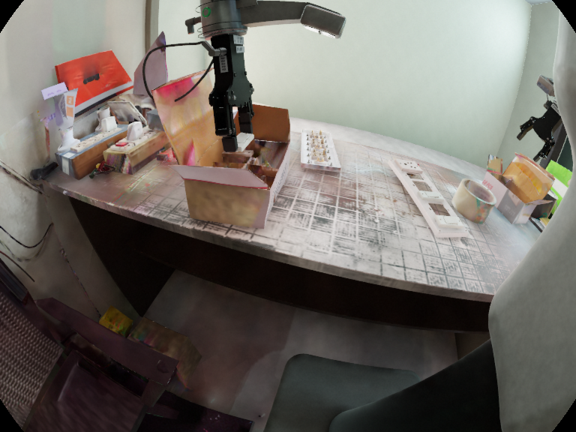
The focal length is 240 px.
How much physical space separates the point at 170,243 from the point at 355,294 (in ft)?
2.217

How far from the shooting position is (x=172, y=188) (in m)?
0.370

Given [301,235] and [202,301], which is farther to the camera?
[202,301]

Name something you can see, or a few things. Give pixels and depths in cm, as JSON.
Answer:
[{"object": "white assembled switchboard", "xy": [319, 150], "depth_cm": 50.9}]

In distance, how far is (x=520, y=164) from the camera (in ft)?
1.372

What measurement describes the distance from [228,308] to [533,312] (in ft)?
3.652

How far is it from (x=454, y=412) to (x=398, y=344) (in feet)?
3.188

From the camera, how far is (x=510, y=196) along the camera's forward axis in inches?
15.24

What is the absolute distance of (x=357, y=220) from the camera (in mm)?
342

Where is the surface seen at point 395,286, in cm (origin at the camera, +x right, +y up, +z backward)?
(13.5, -8.9, -26.6)

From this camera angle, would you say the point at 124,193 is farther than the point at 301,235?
Yes

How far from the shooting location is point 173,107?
0.247 meters

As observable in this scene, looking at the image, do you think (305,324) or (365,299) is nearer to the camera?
(365,299)

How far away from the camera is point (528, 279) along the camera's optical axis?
9.4cm

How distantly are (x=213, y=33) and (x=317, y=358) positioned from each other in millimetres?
815

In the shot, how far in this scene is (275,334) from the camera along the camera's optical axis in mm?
951

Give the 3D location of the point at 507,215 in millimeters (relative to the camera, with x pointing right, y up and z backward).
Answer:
(537, 1, -398)

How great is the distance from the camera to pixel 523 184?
0.407 metres
